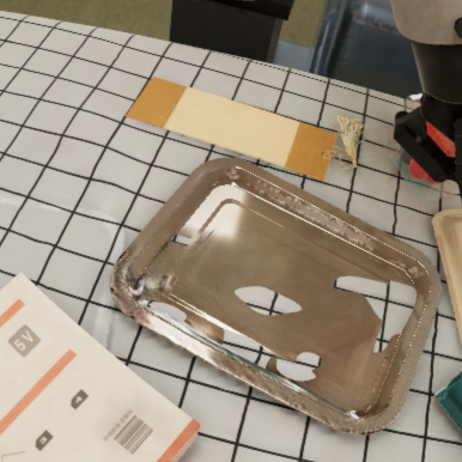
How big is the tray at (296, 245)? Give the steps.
Physical size ≈ 25.0 cm
Opposite edges: (149, 221), (418, 361)
Size in pixels = √((418 − 149)² + (361 − 221)²) = 303 px
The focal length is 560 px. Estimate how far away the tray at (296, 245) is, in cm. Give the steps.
Depth = focal length × physical size / size in pixels = 560 × 25.0 / 303 = 46.2 cm
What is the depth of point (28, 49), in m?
0.563
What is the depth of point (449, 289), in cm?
49.6
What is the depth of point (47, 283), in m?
0.419
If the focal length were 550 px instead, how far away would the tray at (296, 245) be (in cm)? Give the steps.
Depth = focal length × physical size / size in pixels = 550 × 25.0 / 303 = 45.4 cm
